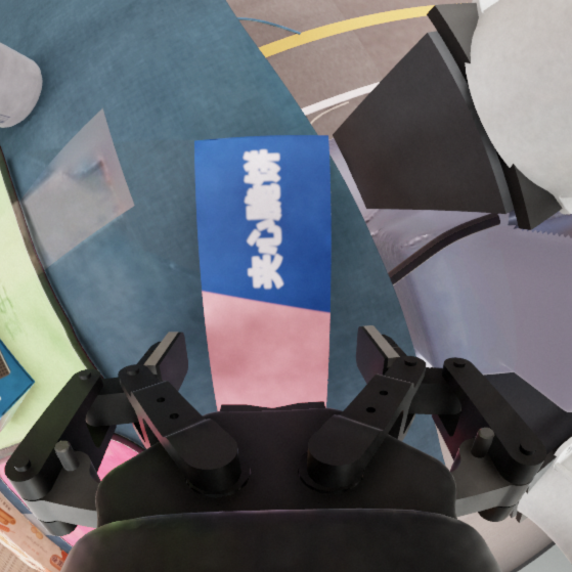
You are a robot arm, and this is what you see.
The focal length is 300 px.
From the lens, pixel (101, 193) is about 15 cm away.
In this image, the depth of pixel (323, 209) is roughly 12 cm.
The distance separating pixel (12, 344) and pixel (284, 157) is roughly 25 cm.
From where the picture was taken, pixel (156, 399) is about 8 cm away.
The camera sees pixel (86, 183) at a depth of 15 cm.
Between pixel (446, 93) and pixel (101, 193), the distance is 24 cm.
